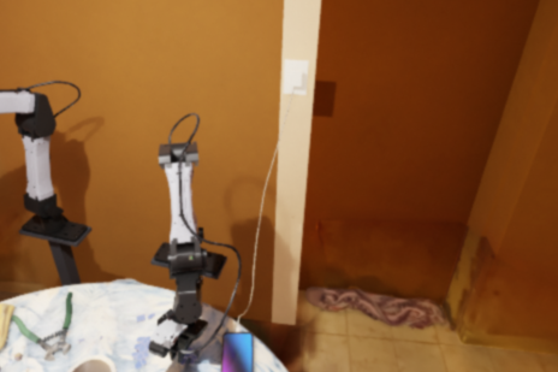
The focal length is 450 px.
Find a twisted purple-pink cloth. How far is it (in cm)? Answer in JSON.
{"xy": [421, 311], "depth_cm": 205.2}
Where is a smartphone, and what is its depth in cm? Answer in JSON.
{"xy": [236, 350], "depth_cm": 107.9}
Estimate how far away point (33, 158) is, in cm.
126.5
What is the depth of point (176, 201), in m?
1.006
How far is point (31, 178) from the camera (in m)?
1.291
